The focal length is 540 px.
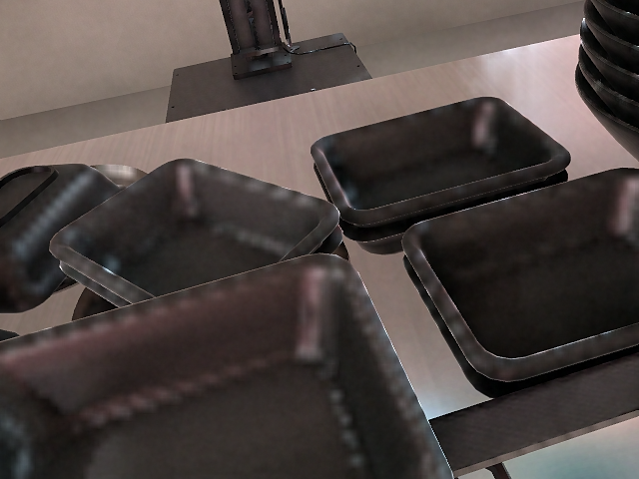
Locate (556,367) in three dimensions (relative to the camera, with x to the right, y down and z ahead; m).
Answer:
(0.059, 0.032, 0.134)

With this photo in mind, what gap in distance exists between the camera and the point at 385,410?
9.5 cm

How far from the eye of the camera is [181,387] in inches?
4.93

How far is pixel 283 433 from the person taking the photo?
0.374 ft

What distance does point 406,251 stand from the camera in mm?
176

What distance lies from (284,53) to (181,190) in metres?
1.431

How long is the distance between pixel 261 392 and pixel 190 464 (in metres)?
0.021

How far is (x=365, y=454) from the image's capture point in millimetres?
105

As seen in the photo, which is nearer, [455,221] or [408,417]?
[408,417]

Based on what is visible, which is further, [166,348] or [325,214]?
[325,214]

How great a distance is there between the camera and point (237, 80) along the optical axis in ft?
4.907

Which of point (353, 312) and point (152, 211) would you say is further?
point (152, 211)

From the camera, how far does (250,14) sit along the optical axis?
1.443 metres

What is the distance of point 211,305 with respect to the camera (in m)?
0.121

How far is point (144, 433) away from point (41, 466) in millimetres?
23

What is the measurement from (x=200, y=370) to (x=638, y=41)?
17.1cm

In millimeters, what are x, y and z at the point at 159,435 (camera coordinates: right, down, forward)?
(-35, 43, 118)
